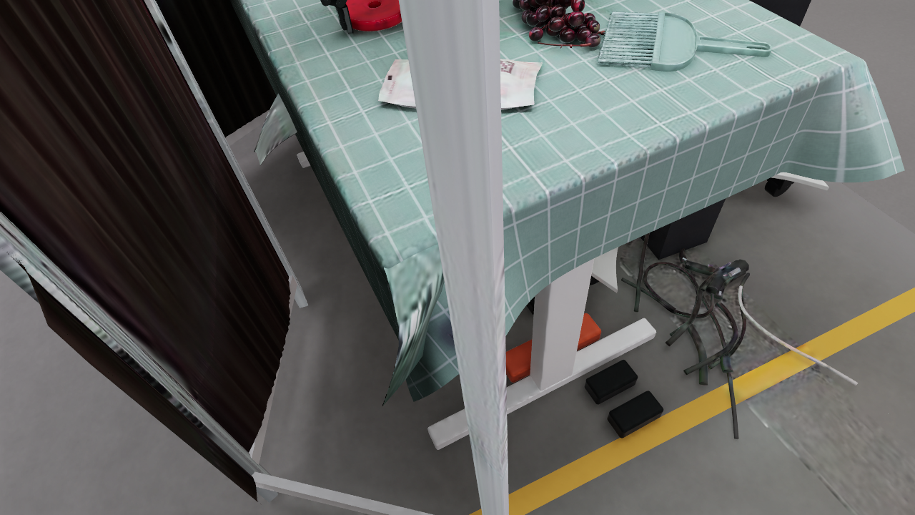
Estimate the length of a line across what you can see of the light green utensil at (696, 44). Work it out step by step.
Real span ~ 18.9 cm
Opposite edges: (605, 35), (771, 52)
Span in pixels = sqrt((771 - 605)**2 + (52 - 35)**2) = 167 px
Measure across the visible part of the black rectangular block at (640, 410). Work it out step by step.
Real span ~ 10.4 cm
Opposite edges: (612, 426), (658, 401)
Span in pixels = sqrt((658 - 612)**2 + (426 - 401)**2) = 52 px
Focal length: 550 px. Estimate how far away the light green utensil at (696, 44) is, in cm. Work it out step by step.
Depth = focal length * real span / span in pixels = 550 * 18.9 / 167 = 62.2 cm
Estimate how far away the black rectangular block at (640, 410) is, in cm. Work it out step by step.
Depth = focal length * real span / span in pixels = 550 * 10.4 / 52 = 110.0 cm
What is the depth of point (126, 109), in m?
0.675
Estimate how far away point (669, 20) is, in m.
0.693
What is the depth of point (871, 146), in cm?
63.6
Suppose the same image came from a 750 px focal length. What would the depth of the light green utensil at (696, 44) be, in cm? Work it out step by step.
Depth = focal length * real span / span in pixels = 750 * 18.9 / 167 = 84.9 cm
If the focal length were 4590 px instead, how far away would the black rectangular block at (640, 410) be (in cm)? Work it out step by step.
Depth = focal length * real span / span in pixels = 4590 * 10.4 / 52 = 918.0 cm
